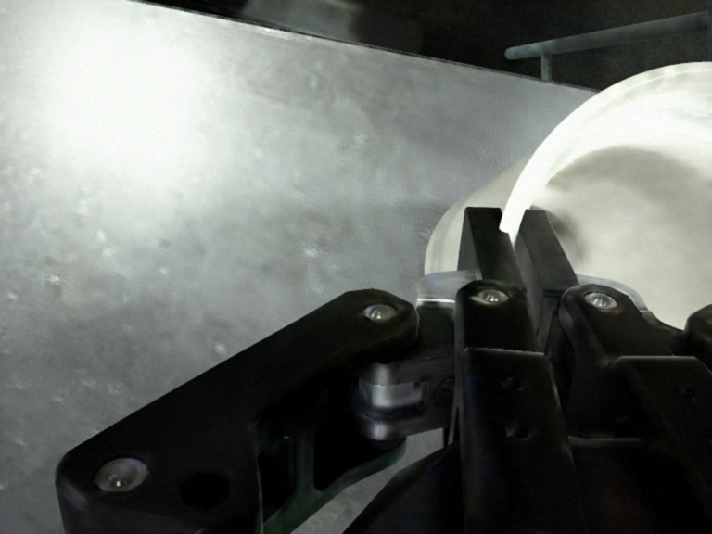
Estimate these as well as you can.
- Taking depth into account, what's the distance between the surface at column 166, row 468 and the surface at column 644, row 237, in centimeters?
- 19.6 cm or so.
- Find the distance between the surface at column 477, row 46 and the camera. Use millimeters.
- Close to 1341 mm.
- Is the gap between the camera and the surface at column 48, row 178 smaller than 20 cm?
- No.
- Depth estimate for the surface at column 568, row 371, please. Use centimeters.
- 12.8 cm, roughly.
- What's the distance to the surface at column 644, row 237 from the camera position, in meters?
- About 0.246 m from the camera.
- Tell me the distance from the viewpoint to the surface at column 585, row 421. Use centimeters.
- Its depth is about 11.5 cm.
